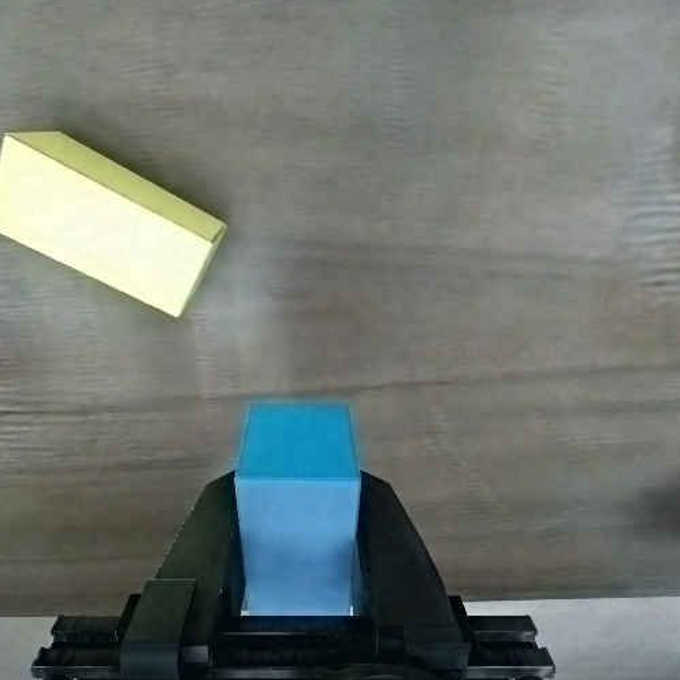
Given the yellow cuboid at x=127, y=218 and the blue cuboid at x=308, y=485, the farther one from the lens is the yellow cuboid.
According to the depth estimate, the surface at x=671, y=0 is 0.131 meters from the camera.
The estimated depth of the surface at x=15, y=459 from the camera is 0.183 meters.
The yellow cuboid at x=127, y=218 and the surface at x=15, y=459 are 0.147 meters apart.
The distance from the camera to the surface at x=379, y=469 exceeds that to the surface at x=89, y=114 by 0.081 meters.
